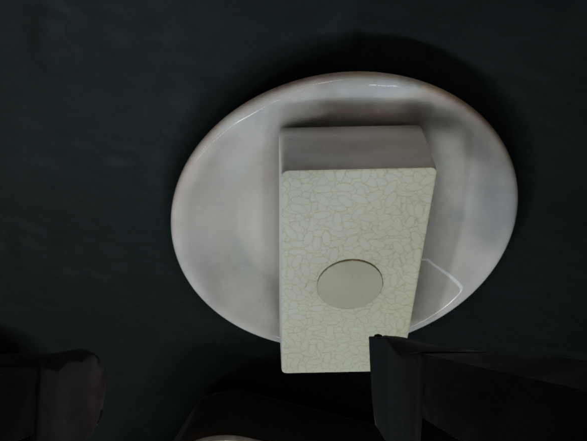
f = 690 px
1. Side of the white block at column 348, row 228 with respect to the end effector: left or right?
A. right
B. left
A. right
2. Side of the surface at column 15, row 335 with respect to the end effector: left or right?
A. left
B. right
A. left
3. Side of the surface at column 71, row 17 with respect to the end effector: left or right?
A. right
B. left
B. left
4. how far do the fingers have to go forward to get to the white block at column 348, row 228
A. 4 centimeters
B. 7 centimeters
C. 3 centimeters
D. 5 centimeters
D. 5 centimeters
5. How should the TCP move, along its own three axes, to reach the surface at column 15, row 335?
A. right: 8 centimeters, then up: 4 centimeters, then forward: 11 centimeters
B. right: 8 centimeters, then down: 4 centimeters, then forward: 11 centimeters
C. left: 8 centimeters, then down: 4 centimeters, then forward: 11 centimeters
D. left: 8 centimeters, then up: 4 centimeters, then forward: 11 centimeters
C. left: 8 centimeters, then down: 4 centimeters, then forward: 11 centimeters
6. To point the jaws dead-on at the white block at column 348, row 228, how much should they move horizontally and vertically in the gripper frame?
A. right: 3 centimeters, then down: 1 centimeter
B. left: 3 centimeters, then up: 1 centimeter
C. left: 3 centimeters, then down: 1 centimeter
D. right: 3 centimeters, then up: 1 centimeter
D. right: 3 centimeters, then up: 1 centimeter
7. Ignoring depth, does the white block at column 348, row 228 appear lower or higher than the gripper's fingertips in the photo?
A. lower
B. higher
B. higher
